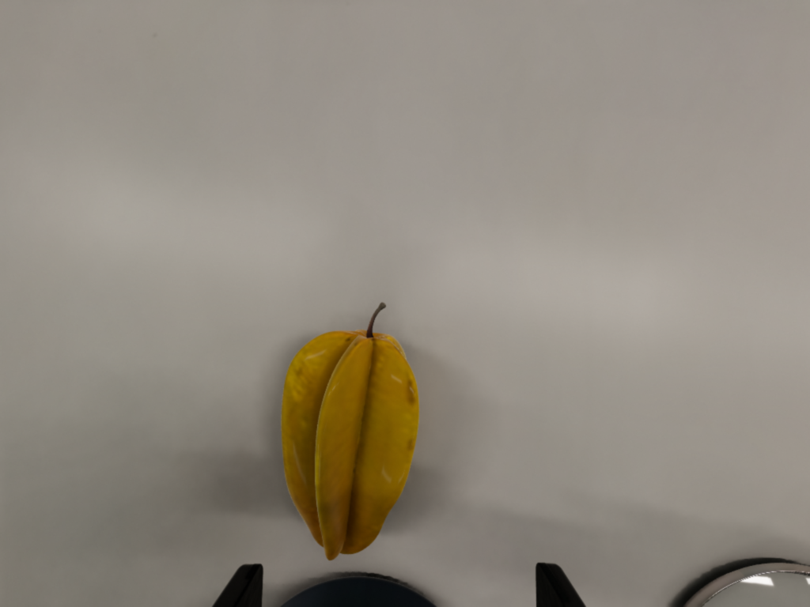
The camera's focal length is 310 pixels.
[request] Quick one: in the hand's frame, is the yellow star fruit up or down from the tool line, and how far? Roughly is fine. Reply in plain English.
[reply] The TCP, moving up or down in the tool frame to center on the yellow star fruit, needs to go 0.04 m up.
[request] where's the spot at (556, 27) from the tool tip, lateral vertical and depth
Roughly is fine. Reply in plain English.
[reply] Using the gripper's own axes, the move from the fingertips to the spot at (556, 27) is 0.11 m to the right, 0.30 m up and 0.10 m forward.
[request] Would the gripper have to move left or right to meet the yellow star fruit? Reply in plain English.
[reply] With the gripper as reference, the yellow star fruit sits to the left.
